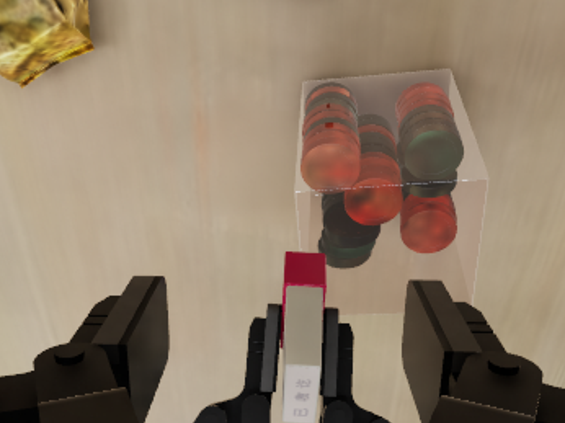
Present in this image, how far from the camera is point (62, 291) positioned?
0.504 m

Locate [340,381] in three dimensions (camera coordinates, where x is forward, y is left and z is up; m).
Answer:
(0.282, -0.024, -0.072)

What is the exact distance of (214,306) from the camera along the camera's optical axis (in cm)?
50.5

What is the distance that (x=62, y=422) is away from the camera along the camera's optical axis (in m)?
0.084

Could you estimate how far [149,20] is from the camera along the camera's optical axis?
1.255 ft

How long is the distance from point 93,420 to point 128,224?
0.389 m

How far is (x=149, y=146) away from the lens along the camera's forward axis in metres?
0.428

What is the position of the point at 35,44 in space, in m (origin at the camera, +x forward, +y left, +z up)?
(0.346, 0.126, 0.084)

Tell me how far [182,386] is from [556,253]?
12.19 inches

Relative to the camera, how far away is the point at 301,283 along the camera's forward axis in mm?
277

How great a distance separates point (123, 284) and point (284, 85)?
0.199m

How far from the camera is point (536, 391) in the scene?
10.3 centimetres

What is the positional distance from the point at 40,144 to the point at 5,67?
7.9 cm

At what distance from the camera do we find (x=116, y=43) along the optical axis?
391 mm

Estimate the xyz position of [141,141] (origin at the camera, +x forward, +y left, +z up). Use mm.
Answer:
(426, 89, 44)

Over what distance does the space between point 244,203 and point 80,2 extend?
158 mm

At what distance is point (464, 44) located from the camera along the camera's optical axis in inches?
15.10
